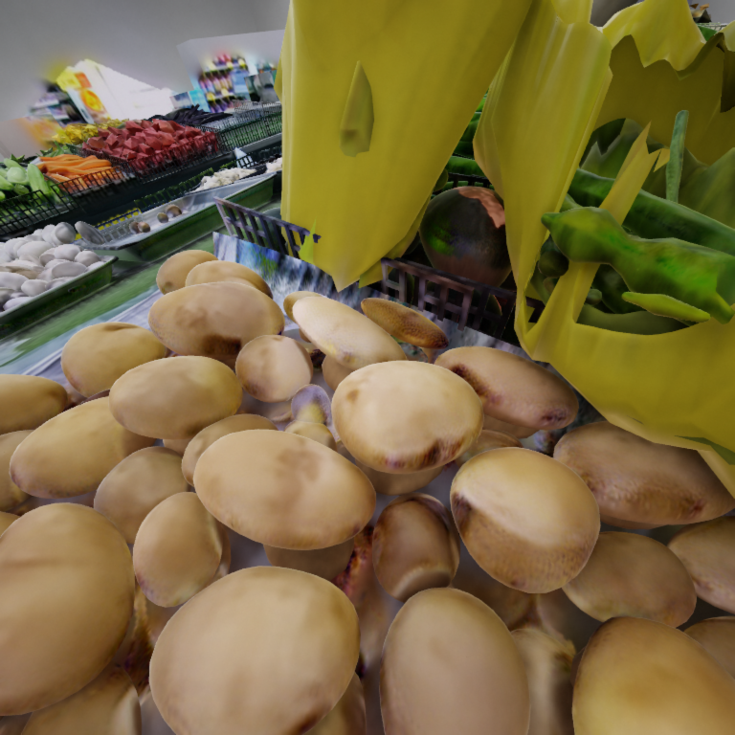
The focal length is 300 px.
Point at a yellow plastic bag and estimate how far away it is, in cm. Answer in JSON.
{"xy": [421, 71], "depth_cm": 19.0}
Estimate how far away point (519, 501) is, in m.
0.153
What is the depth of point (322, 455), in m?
0.182
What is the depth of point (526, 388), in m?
0.224
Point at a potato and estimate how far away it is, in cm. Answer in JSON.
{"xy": [556, 536], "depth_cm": 14.3}
